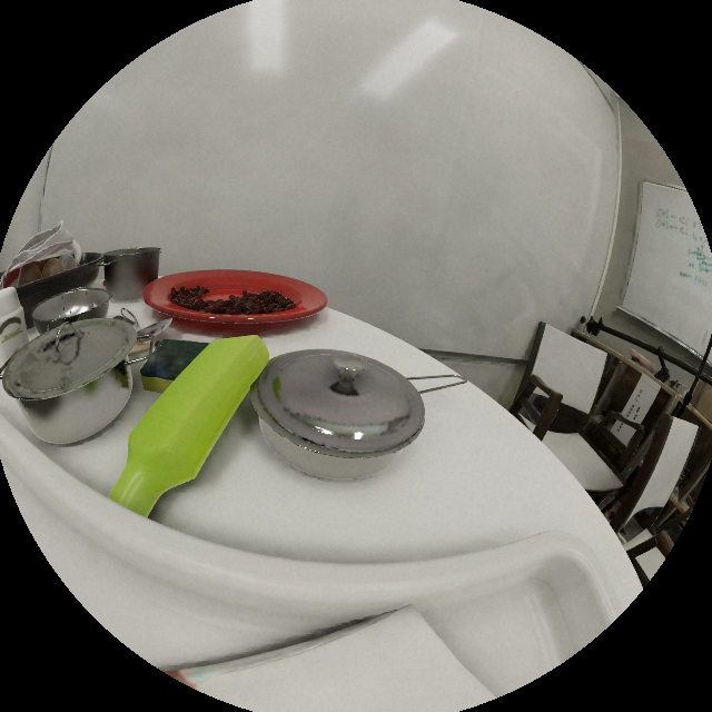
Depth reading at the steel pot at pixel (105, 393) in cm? around 8.8 cm
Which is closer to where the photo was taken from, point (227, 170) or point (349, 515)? point (349, 515)
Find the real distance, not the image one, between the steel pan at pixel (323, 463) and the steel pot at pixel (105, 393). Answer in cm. around 12.4 cm
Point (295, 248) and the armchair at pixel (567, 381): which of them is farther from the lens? the armchair at pixel (567, 381)
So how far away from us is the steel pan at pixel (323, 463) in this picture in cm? around 10.7 cm
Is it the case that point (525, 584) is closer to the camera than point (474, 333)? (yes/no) yes
